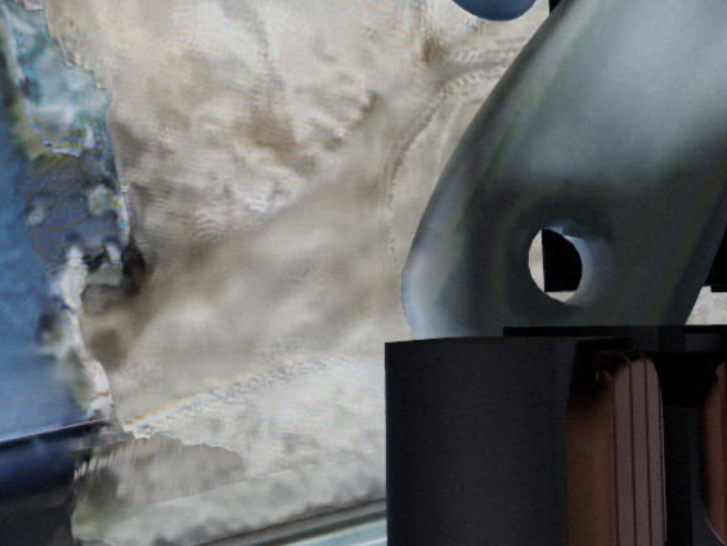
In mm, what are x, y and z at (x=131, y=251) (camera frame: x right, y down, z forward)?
(-72, -7, 229)

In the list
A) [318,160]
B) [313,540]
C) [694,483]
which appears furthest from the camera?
[313,540]

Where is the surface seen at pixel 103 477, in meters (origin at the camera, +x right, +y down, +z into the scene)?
(-0.082, 0.065, 0.233)

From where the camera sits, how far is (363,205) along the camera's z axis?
0.197 metres

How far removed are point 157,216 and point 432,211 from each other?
0.151 metres

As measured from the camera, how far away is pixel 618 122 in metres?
0.076

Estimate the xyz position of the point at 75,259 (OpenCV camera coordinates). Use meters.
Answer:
(-0.093, -0.004, 0.239)

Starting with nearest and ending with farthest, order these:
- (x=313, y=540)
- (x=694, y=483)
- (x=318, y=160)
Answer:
1. (x=694, y=483)
2. (x=318, y=160)
3. (x=313, y=540)

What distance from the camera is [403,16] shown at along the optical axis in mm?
185

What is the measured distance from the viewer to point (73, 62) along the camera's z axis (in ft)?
0.742

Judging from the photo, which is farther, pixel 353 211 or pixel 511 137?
pixel 353 211

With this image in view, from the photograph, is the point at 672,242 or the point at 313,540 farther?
the point at 313,540

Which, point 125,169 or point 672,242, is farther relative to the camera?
point 125,169

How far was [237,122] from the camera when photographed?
191mm

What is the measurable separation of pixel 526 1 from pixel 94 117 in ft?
0.613

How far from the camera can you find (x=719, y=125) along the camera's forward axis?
0.078m

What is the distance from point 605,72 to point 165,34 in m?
0.135

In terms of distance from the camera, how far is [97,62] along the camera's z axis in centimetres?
20.9

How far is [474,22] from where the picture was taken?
0.195 metres

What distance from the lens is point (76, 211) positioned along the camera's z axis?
0.776 feet

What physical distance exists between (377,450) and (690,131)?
0.163 metres

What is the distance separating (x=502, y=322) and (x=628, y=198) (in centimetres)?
1.9

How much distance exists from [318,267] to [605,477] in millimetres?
159
